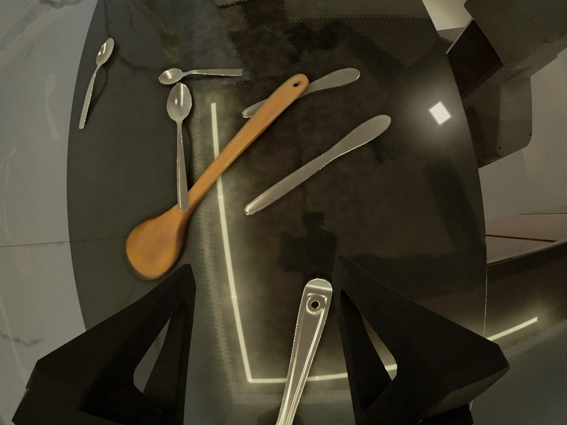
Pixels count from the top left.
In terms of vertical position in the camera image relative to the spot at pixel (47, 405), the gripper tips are further up.
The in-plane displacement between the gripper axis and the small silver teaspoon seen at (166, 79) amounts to 13 cm left and 7 cm up.
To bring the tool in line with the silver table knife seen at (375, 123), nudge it right.
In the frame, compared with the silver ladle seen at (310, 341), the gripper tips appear higher.
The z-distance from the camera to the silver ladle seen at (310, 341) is 27 cm.
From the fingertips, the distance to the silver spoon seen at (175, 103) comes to 27 cm.
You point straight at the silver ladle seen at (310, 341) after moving 4 cm right and 18 cm down.
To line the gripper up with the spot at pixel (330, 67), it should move 8 cm right and 8 cm up.
